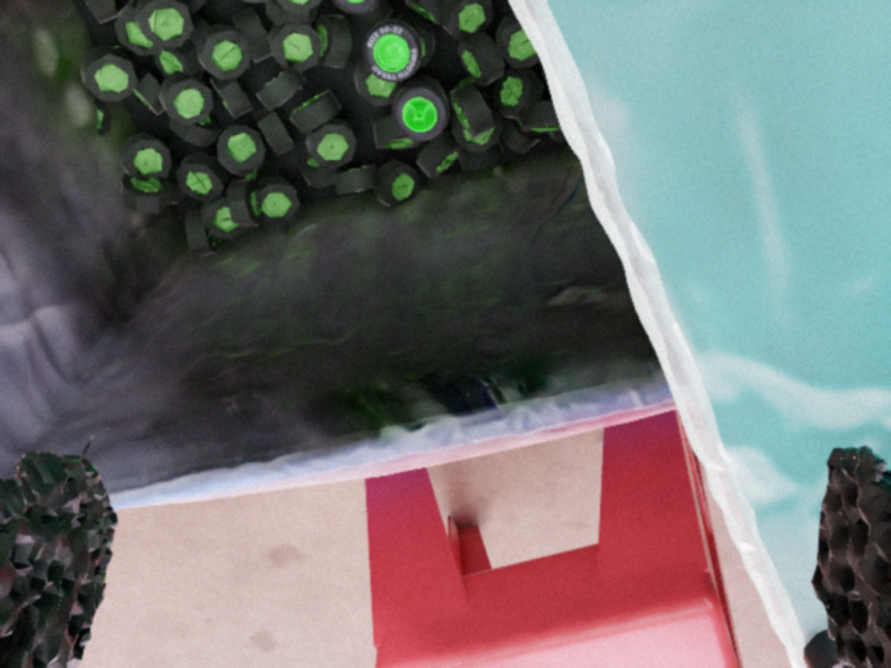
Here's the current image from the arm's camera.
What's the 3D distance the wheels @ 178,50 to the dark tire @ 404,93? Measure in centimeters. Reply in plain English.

23 cm

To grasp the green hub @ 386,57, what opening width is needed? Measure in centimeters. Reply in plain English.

Close to 3 cm.

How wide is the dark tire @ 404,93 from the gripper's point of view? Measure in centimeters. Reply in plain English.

It's about 5 cm across.

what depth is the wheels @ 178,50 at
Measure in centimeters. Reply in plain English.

About 75 cm from the camera.

